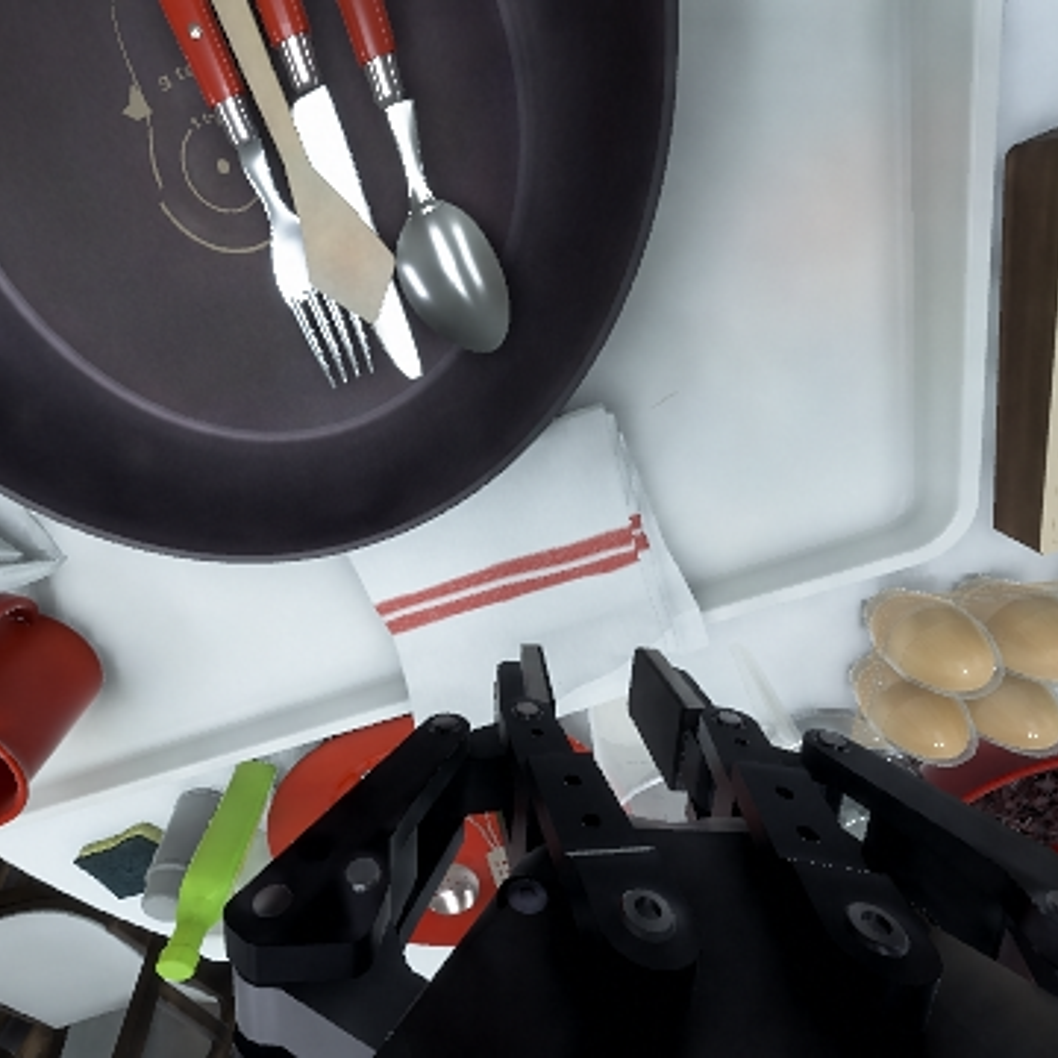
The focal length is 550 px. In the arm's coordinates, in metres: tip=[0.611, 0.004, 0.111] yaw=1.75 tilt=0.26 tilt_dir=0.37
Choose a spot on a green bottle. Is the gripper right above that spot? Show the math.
Green bottle: pixel (216, 877)
Going straight down, the gripper lands at: (533, 509)
Gap right in the image ≈ -0.167 m
Gap up in the image ≈ -0.209 m
Image right, in the arm's axes = (cos(yaw), sin(yaw)) = (cos(1.75), sin(1.75)) = (-0.178, 0.984)
Image up, in the arm's axes = (-sin(yaw), cos(yaw)) = (-0.984, -0.178)
Move = gap right × image right + gap up × image up = -0.167 × (-0.178, 0.984) + (-0.209) × (-0.984, -0.178) = (0.235, -0.127) m
Target = tip + move = (0.611, 0.004) + (0.235, -0.127) = (0.846, -0.123) m
Distance to move = √(0.235² + (-0.127)²) = 0.267 m
Lined up (within 0.02 m)? 0.267 ≥ 0.02, so no
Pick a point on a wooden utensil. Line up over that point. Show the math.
Wooden utensil: pixel (336, 271)
Going straight down, the gripper lands at: (533, 509)
Gap right in the image ≈ -0.091 m
Gap up in the image ≈ 0.102 m
Image right, in the arm's axes = (cos(yaw), sin(yaw)) = (cos(1.75), sin(1.75)) = (-0.178, 0.984)
Image up, in the arm's axes = (-sin(yaw), cos(yaw)) = (-0.984, -0.178)
Move = gap right × image right + gap up × image up = -0.091 × (-0.178, 0.984) + 0.102 × (-0.984, -0.178) = (-0.084, -0.108) m
Target = tip + move = (0.611, 0.004) + (-0.084, -0.108) = (0.527, -0.104) m
Distance to move = √((-0.084)² + (-0.108)²) = 0.137 m
Lined up before the move (within 0.02 m)? 0.137 ≥ 0.02, so no
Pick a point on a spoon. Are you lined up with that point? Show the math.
Spoon: pixel (427, 257)
Going straight down, the gripper lands at: (533, 509)
Gap right in the image ≈ -0.053 m
Gap up in the image ≈ 0.109 m
Image right, in the arm's axes = (cos(yaw), sin(yaw)) = (cos(1.75), sin(1.75)) = (-0.178, 0.984)
Image up, in the arm's axes = (-sin(yaw), cos(yaw)) = (-0.984, -0.178)
Move = gap right × image right + gap up × image up = -0.053 × (-0.178, 0.984) + 0.109 × (-0.984, -0.178) = (-0.098, -0.072) m
Target = tip + move = (0.611, 0.004) + (-0.098, -0.072) = (0.513, -0.068) m
Distance to move = √((-0.098)² + (-0.072)²) = 0.122 m
Lined up (within 0.02 m)? 0.122 ≥ 0.02, so no
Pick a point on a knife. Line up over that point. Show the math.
Knife: pixel (312, 127)
Going straight down, the gripper lands at: (533, 509)
Gap right in the image ≈ -0.097 m
Gap up in the image ≈ 0.152 m
Image right, in the arm's axes = (cos(yaw), sin(yaw)) = (cos(1.75), sin(1.75)) = (-0.178, 0.984)
Image up, in the arm's axes = (-sin(yaw), cos(yaw)) = (-0.984, -0.178)
Move = gap right × image right + gap up × image up = -0.097 × (-0.178, 0.984) + 0.152 × (-0.984, -0.178) = (-0.132, -0.123) m
Target = tip + move = (0.611, 0.004) + (-0.132, -0.123) = (0.479, -0.119) m
Distance to move = √((-0.132)² + (-0.123)²) = 0.180 m
Lined up before the move (within 0.02 m)? 0.180 ≥ 0.02, so no
